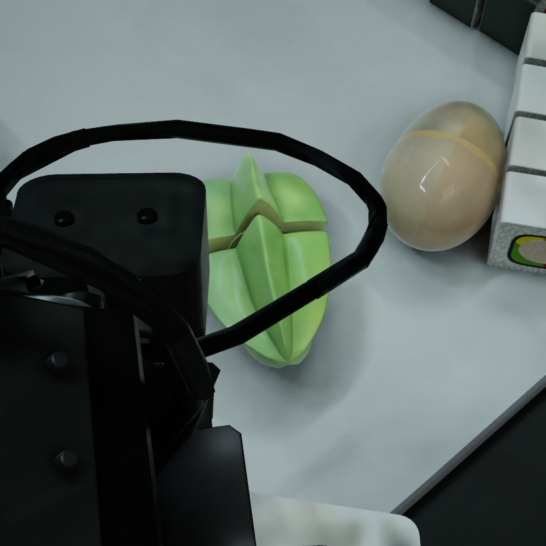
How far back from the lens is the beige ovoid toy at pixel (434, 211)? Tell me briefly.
Estimated at 576 millimeters.

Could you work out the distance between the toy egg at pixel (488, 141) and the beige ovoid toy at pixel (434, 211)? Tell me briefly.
Straight line: 36 millimeters.

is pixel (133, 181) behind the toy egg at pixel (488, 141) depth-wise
no

